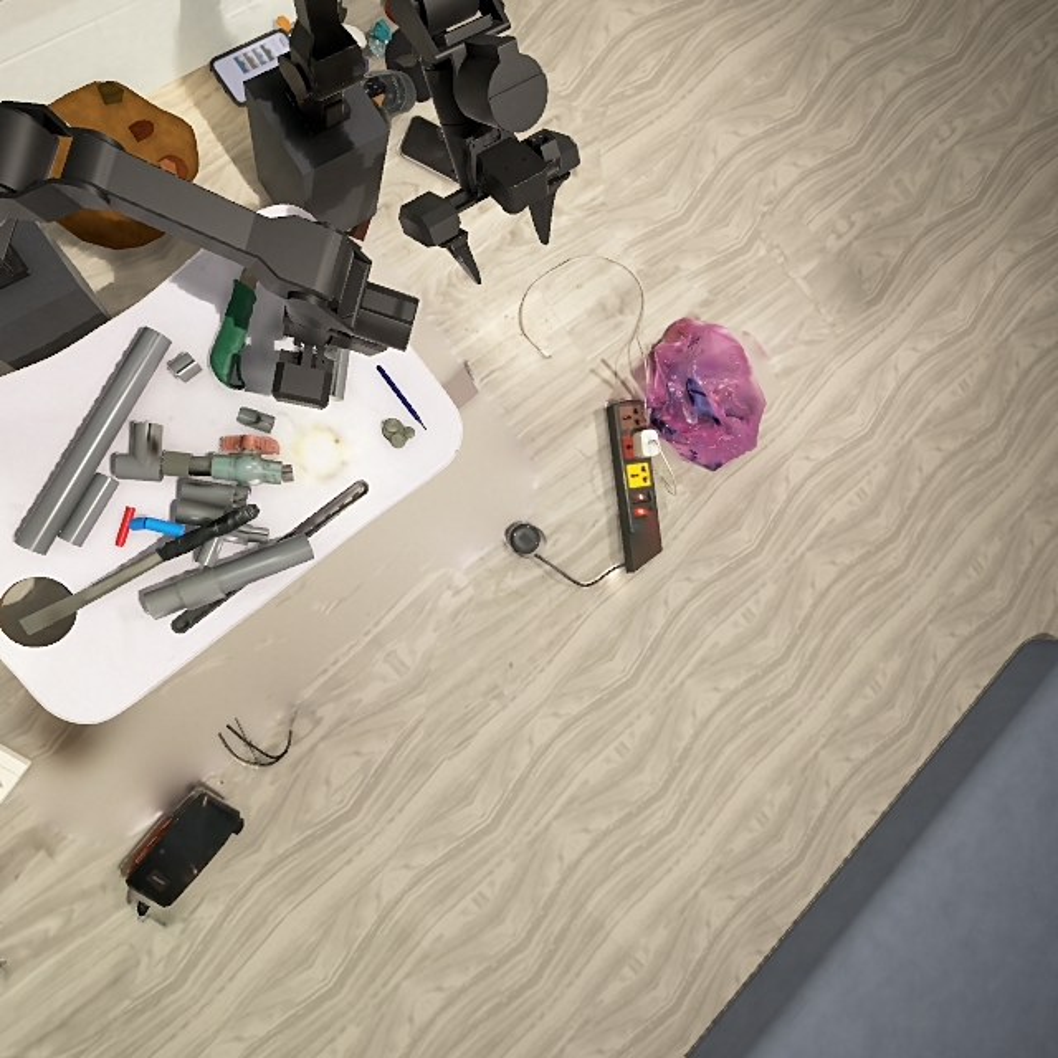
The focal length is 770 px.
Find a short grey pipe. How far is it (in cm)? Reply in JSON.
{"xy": [101, 481], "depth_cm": 93.4}
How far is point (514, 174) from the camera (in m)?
0.694
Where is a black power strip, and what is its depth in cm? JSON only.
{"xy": [629, 491], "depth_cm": 140.7}
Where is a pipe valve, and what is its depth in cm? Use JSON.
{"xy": [182, 463], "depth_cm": 95.5}
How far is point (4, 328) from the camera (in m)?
0.947
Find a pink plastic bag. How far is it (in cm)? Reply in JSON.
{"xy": [714, 404], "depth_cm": 138.3}
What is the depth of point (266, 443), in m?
0.990
